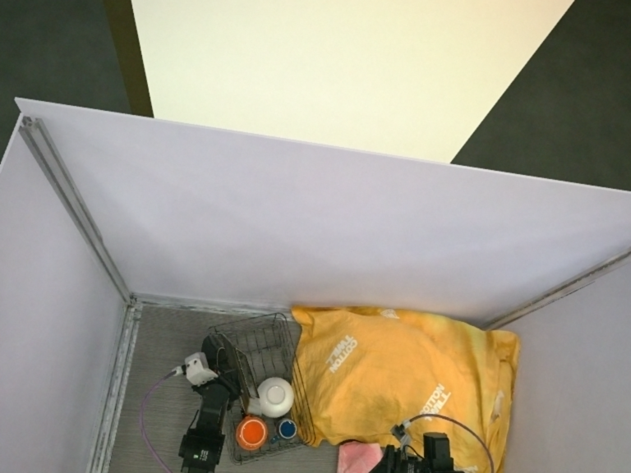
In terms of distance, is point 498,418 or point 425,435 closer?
point 425,435

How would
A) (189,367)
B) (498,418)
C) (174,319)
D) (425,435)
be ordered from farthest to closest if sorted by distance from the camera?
(174,319) > (498,418) > (425,435) > (189,367)

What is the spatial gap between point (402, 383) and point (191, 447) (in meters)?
0.704

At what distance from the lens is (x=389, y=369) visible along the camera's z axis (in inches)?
59.41

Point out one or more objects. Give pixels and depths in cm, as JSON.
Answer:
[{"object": "orange mug", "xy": [255, 426], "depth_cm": 144.4}, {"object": "dark blue mug", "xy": [286, 434], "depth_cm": 145.5}, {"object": "white bowl", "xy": [275, 389], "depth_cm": 151.4}, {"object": "square plate", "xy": [230, 346], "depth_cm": 131.0}]

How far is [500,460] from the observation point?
1.524 meters

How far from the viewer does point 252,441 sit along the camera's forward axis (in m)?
1.427

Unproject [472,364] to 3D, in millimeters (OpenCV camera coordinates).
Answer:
(485, 396, 1555)

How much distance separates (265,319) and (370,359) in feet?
1.274

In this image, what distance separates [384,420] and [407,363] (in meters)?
0.191

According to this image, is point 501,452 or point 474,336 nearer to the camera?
point 501,452

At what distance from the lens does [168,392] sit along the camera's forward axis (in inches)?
60.87

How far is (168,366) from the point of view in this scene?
1577 mm

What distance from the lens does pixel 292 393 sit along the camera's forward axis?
154.9 cm

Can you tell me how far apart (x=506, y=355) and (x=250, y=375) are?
78.4 centimetres

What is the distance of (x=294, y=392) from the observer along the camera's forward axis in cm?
160.4

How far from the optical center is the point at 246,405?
1243 millimetres

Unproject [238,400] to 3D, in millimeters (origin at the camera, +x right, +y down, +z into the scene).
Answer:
(-240, 513, 1572)
